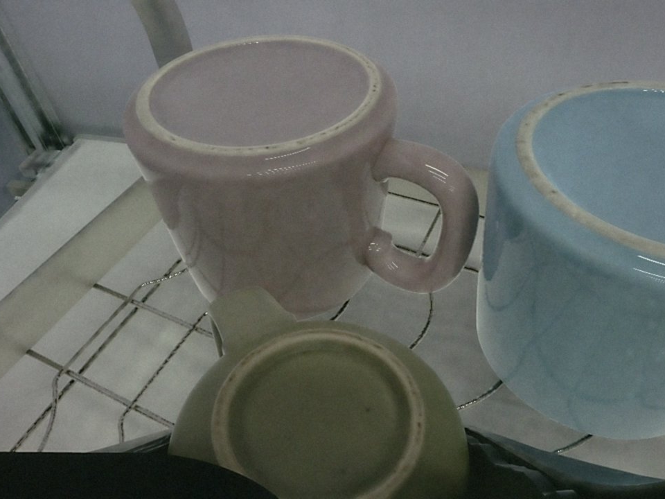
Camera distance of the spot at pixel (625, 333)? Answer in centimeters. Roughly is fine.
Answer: 14 cm
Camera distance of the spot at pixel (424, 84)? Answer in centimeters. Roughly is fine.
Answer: 37 cm
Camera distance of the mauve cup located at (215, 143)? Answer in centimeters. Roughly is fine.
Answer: 18 cm
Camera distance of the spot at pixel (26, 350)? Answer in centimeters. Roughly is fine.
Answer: 23 cm
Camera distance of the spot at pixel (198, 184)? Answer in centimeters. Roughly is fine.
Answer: 17 cm
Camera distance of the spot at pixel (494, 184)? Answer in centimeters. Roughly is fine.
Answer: 16 cm
